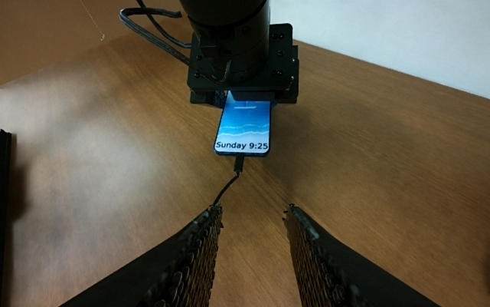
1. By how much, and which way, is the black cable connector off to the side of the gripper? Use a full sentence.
The left/right displacement of the black cable connector relative to the tool tip is 20 millimetres to the left.
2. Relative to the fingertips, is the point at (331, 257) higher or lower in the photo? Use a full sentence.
The point at (331, 257) is lower in the photo.
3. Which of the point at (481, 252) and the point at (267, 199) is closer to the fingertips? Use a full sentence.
Given the point at (267, 199) and the point at (481, 252), the closer one to the gripper is the point at (267, 199).
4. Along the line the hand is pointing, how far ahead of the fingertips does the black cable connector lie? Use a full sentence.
To be level with the black cable connector, the gripper must still advance 91 millimetres.
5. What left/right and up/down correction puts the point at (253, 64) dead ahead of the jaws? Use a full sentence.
To face the point at (253, 64) head-on, the hand should translate 2 millimetres to the left and 91 millimetres up.
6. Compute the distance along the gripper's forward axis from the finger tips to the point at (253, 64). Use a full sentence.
Projected onto the approach axis, the distance from the fingertips to the point at (253, 64) comes to 71 millimetres.
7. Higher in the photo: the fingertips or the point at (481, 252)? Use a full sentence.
In the photo, the fingertips appear higher than the point at (481, 252).
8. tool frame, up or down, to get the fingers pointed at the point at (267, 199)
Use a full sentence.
In the gripper's frame, the vertical direction toward the point at (267, 199) is down.
